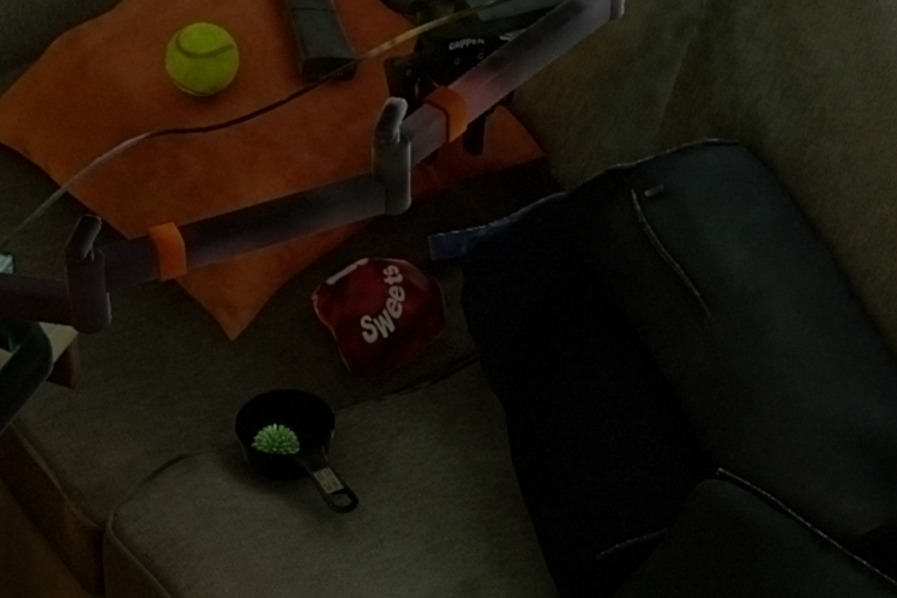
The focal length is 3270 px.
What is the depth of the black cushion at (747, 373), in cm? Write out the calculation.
Actual span: about 16.7 cm
Edge pixels: (684, 413), (859, 304)
Span in pixels = sqrt((859 - 684)^2 + (413 - 304)^2) = 206 px
Depth = focal length * actual span / span in pixels = 3270 * 16.7 / 206 = 265.1 cm
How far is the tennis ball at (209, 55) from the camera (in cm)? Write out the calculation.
Actual span: about 6.4 cm
Edge pixels: (170, 75), (234, 43)
Span in pixels = sqrt((234 - 170)^2 + (75 - 43)^2) = 72 px
Depth = focal length * actual span / span in pixels = 3270 * 6.4 / 72 = 290.7 cm
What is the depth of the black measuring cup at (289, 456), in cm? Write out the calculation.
Actual span: about 7.1 cm
Edge pixels: (250, 468), (330, 445)
Span in pixels = sqrt((330 - 250)^2 + (468 - 445)^2) = 83 px
Depth = focal length * actual span / span in pixels = 3270 * 7.1 / 83 = 279.7 cm
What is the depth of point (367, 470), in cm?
278.3
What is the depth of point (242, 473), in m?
2.770
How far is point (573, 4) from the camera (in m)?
2.266
